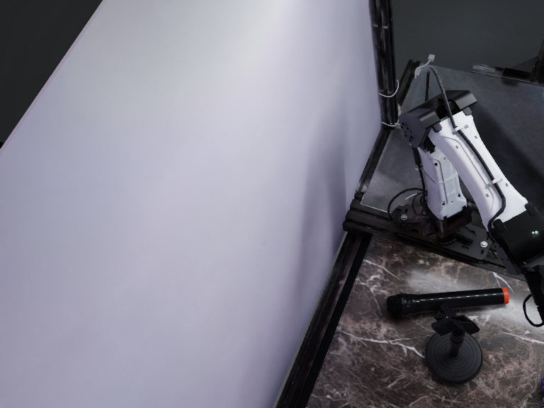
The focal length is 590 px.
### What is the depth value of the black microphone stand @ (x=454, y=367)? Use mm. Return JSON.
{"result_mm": 1164}

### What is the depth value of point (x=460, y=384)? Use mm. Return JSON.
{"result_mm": 1165}

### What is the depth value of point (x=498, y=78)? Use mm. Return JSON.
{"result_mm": 1467}

